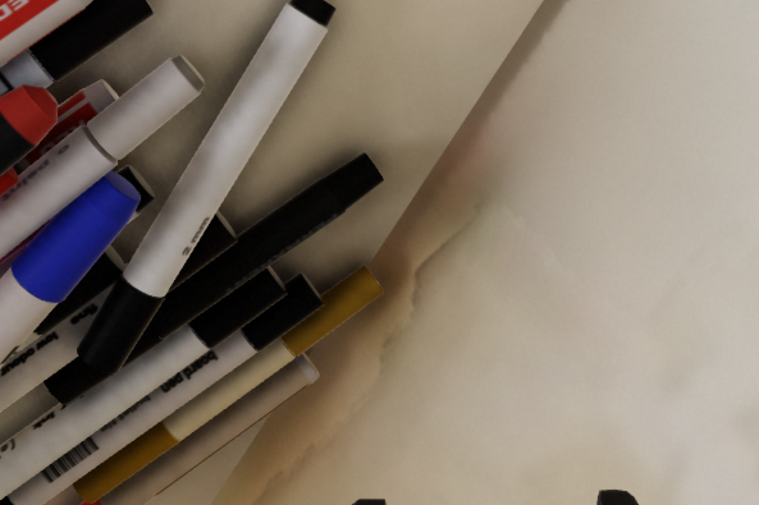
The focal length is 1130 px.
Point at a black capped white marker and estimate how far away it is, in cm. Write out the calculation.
Location: (291, 50)
Endpoints: (208, 130), (250, 155)
Size in the image = √((250 - 208)² + (155 - 130)²) = 49 px
Real size ≈ 1.5 cm
Distance = focal length × real size / size in the image = 1130 × 1.5 / 49 = 34.6 cm
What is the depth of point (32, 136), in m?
0.302
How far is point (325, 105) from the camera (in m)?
0.386
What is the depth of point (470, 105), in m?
0.417
